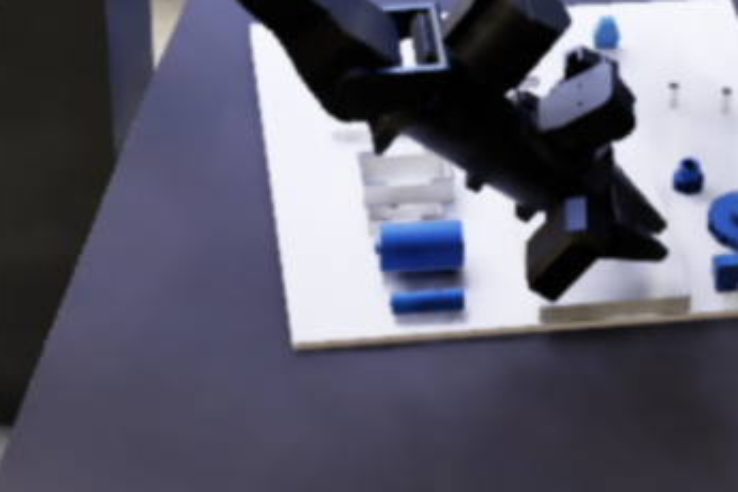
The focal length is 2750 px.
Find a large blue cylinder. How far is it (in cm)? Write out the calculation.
Position in the image: (433, 251)
Edges: (374, 248), (463, 243)
Span in the image = sqrt((463 - 374)**2 + (248 - 243)**2) = 89 px
Actual span ~ 6.2 cm
Depth = focal length * actual span / span in the image = 2750 * 6.2 / 89 = 191.6 cm
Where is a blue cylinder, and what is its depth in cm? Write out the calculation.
Position in the image: (420, 302)
Edges: (389, 304), (463, 298)
Span in the image = sqrt((463 - 389)**2 + (304 - 298)**2) = 74 px
Actual span ~ 5.0 cm
Depth = focal length * actual span / span in the image = 2750 * 5.0 / 74 = 185.8 cm
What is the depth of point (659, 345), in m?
1.855
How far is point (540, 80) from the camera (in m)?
2.079
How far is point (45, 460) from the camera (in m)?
1.740
